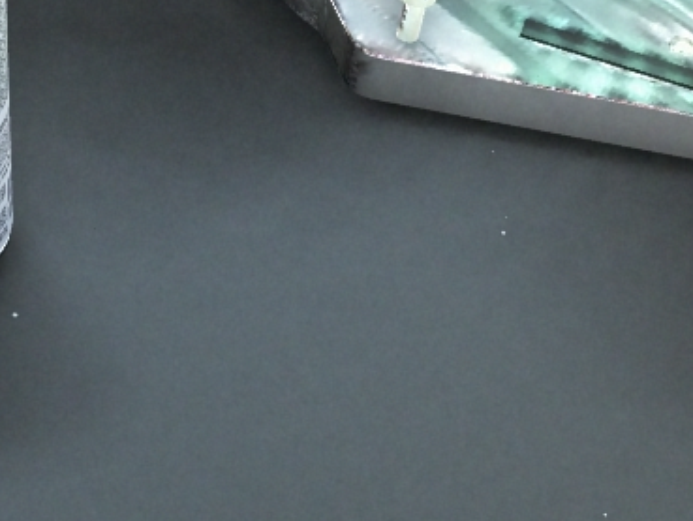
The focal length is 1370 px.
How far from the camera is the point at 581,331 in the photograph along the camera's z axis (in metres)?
0.44

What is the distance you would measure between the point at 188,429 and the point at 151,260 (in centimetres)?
6.4

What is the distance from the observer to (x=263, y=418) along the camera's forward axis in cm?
39.8

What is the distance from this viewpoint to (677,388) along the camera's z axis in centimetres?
43.0

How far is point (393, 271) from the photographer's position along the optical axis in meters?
0.44

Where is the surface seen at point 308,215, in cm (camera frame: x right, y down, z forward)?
(-1.2, -1.5, 45.4)

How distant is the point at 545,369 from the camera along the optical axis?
1.400 ft

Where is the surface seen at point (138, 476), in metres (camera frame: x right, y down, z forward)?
(-0.058, 0.060, 0.379)

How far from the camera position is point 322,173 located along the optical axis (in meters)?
0.47

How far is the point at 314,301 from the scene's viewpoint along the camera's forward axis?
0.43 metres

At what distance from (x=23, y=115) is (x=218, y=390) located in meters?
0.13

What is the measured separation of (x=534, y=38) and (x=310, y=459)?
7.51 inches

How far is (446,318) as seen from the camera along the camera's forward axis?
1.423ft

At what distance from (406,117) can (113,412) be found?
0.17 meters

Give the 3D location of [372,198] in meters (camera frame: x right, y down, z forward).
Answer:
(0.009, -0.021, 0.464)

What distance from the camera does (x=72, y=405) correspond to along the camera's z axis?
15.37 inches

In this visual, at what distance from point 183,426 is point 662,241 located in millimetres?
180
